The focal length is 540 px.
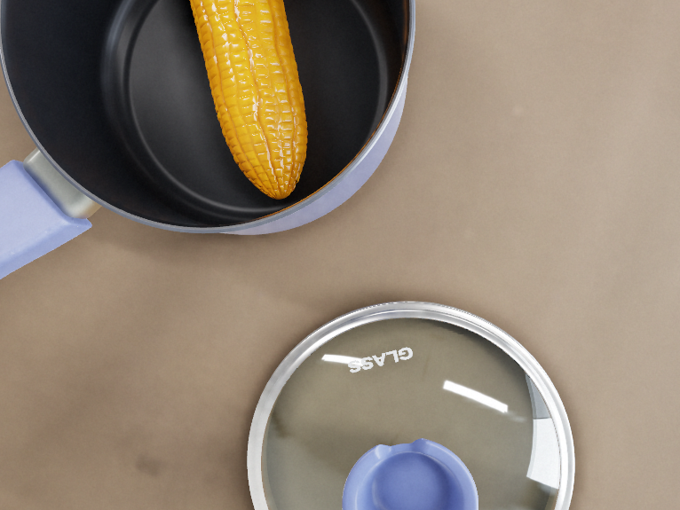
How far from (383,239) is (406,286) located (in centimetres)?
2.8

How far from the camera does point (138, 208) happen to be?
245 millimetres

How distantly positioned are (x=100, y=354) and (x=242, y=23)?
194 millimetres

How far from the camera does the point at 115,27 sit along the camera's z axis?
1.007ft

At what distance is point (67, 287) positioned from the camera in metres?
0.32

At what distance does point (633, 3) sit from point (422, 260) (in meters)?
0.18

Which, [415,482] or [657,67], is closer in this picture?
[415,482]

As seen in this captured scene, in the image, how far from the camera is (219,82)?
26.9 cm

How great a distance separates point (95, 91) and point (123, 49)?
3.0 centimetres

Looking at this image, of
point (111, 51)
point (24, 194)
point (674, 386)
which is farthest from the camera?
point (111, 51)

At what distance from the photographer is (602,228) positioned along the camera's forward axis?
0.28m

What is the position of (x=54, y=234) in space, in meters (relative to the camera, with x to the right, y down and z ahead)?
(-0.121, -0.008, 0.243)

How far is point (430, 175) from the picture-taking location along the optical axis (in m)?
0.29

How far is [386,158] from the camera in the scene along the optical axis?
0.30 m

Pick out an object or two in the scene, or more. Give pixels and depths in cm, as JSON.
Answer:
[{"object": "clear lid", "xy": [346, 485], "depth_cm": 23.5}, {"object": "yellow corn", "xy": [249, 42], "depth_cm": 26.3}]

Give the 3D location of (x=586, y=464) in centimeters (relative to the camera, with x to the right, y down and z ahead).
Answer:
(13.5, 11.4, 28.0)

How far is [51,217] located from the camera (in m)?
0.24

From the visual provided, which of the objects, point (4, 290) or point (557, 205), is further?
point (4, 290)
